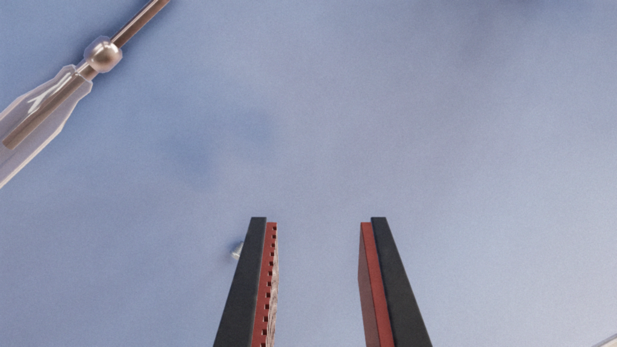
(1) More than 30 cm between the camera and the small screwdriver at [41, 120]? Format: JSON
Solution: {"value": false}
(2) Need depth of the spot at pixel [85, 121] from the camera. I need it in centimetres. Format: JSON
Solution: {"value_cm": 16.1}
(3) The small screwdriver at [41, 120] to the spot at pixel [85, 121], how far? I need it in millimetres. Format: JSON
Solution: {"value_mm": 18}
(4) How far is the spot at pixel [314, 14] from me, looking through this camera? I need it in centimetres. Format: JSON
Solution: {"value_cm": 17.5}
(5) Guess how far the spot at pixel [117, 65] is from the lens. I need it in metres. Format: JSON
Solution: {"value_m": 0.158}
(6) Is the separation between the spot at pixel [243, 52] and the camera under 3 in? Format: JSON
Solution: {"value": false}
